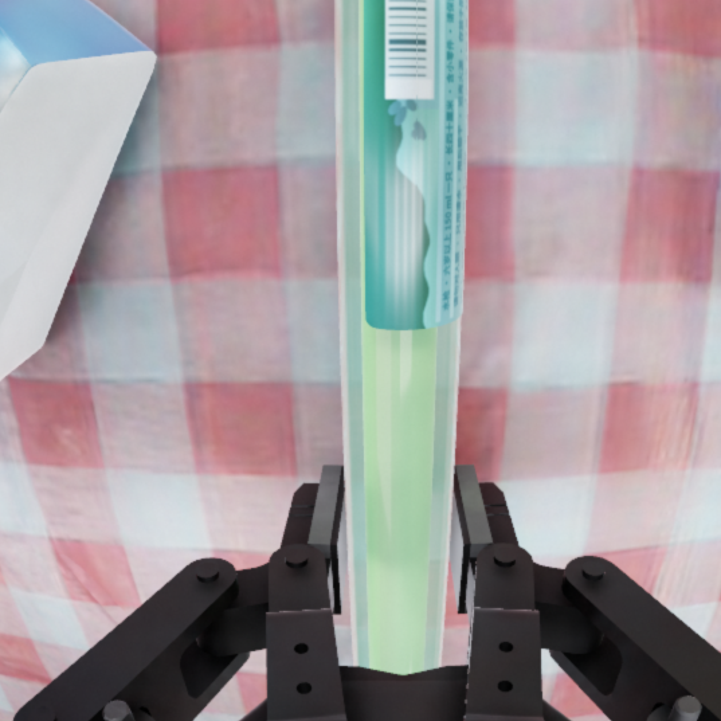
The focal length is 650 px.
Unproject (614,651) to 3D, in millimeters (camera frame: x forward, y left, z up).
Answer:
(126, -55, -65)

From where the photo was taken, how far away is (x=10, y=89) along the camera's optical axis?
0.104m

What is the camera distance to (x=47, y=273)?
6.05 inches

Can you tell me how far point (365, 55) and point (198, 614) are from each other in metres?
0.111

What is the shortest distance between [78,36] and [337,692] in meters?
0.142

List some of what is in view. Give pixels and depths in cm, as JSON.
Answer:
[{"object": "green toy water pump", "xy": [406, 490], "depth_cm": 14.7}]

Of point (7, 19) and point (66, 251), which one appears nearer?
point (7, 19)

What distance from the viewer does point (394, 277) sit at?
12.7 cm

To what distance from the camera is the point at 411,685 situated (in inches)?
4.02

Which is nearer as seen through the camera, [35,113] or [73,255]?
[35,113]

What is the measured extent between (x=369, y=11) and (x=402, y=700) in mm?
123

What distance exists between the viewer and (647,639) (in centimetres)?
10.5

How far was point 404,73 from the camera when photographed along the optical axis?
0.367 ft

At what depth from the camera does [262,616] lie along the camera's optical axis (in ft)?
0.422

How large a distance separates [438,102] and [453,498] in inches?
3.74

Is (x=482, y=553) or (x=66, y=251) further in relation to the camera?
(x=66, y=251)

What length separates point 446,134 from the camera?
0.390 feet

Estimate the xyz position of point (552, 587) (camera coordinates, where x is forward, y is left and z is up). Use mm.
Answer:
(129, -40, -49)
